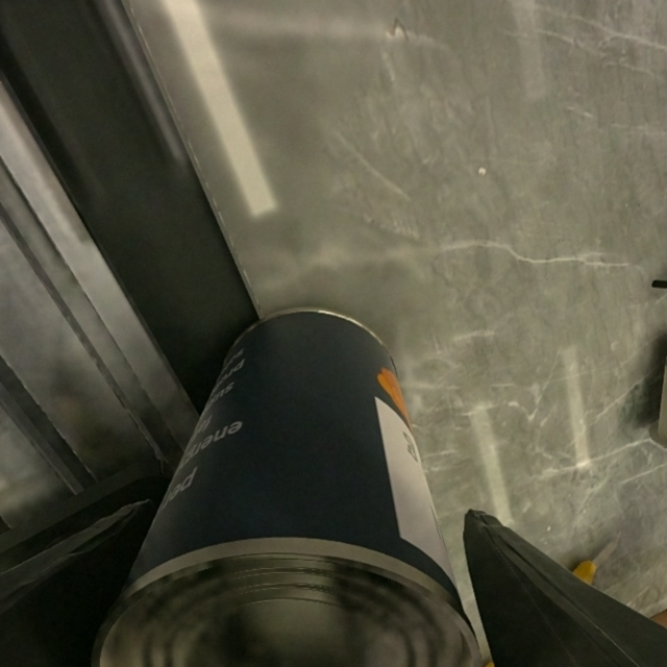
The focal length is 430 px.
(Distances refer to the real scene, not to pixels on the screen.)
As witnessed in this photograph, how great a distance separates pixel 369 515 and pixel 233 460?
3.1cm

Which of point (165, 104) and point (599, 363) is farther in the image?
point (599, 363)

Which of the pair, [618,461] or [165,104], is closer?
[165,104]

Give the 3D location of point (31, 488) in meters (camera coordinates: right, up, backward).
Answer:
(-0.104, -0.053, -0.148)

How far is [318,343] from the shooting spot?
139 mm

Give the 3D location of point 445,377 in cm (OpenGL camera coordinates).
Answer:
(5.6, -2.2, -21.4)

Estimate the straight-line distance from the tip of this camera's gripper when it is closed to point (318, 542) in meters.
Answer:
0.043

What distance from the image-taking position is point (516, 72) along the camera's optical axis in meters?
0.183

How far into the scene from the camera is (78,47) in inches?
5.26

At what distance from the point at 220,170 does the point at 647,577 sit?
1.501ft

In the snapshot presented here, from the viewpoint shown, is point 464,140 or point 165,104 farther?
point 464,140

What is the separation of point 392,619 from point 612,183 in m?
0.236

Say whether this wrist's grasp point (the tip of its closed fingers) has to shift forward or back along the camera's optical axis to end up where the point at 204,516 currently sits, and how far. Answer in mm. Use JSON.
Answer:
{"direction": "back", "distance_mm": 33}

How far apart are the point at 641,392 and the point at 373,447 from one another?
0.270 m

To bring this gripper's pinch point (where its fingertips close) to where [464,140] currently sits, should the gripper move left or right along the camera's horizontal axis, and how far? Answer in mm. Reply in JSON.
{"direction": "right", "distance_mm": 63}

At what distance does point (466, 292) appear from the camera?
20.5cm

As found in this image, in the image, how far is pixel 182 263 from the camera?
0.533 ft

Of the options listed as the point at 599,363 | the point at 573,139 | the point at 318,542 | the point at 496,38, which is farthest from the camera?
the point at 599,363

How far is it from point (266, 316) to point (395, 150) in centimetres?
8.3

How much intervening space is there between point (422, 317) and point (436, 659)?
0.136m

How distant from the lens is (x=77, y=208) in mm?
133

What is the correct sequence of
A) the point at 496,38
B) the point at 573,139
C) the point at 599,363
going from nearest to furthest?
the point at 496,38 → the point at 573,139 → the point at 599,363

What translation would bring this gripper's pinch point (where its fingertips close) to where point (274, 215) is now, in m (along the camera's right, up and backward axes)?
(-0.014, 0.086, -0.047)

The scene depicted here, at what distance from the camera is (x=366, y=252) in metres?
0.178

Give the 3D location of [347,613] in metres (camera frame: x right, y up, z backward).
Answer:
(0.003, -0.051, -0.079)

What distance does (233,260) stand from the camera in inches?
6.68

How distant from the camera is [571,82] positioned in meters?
0.196
